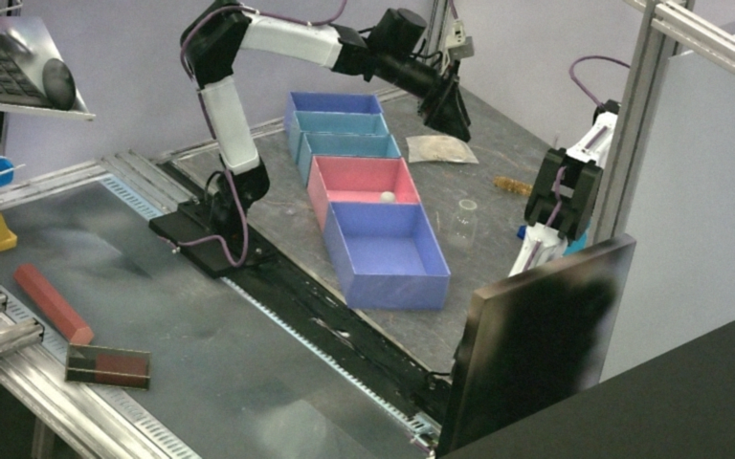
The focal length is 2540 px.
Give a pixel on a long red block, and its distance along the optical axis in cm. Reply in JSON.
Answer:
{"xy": [49, 295], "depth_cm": 407.2}

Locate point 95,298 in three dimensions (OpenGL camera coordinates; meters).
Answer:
(-0.445, -0.113, -4.152)

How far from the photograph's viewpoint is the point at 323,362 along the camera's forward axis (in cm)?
410.8

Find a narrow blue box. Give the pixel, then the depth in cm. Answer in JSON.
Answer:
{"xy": [357, 100], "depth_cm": 474.8}

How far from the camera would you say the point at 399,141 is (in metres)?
4.766

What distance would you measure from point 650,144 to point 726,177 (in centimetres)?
22.9

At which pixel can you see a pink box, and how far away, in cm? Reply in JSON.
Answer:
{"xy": [331, 174], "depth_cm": 454.9}

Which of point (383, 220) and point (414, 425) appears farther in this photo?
point (383, 220)

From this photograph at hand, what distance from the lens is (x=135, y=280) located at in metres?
4.217

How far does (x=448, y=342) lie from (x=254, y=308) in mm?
328

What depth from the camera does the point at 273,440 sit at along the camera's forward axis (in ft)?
12.827

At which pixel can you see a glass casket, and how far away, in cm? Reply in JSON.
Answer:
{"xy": [87, 362], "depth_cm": 395.3}

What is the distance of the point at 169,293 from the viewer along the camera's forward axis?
420.3 cm

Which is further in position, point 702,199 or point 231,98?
point 231,98

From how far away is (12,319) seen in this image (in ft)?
13.363

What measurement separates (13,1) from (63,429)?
0.781 metres

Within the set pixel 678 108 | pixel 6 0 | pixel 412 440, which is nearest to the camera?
pixel 678 108

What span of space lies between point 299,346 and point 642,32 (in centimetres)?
116.3

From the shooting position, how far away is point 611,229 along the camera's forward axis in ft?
10.814

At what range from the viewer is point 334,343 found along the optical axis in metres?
4.160

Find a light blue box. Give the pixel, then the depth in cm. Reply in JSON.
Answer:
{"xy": [352, 149], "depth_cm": 462.3}

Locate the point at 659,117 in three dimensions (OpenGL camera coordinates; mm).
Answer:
(372, 143, -3231)
